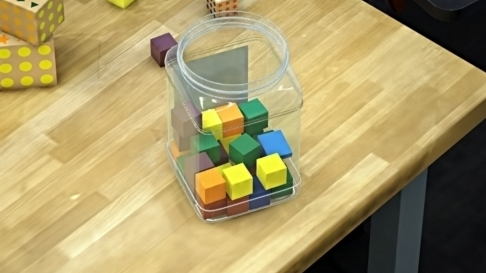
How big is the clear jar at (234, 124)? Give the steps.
Actual span ~ 22.5 cm
Endpoints: (232, 10), (236, 216)
Span in pixels = sqrt((236 - 232)**2 + (216 - 10)**2) = 206 px
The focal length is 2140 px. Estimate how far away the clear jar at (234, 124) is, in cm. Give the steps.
Depth = focal length * actual span / span in pixels = 2140 * 22.5 / 206 = 233.7 cm
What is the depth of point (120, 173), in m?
2.40
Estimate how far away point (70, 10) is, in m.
2.59
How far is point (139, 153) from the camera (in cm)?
242.0
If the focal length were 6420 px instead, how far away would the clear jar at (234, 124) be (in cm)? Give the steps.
Depth = focal length * actual span / span in pixels = 6420 * 22.5 / 206 = 701.2 cm
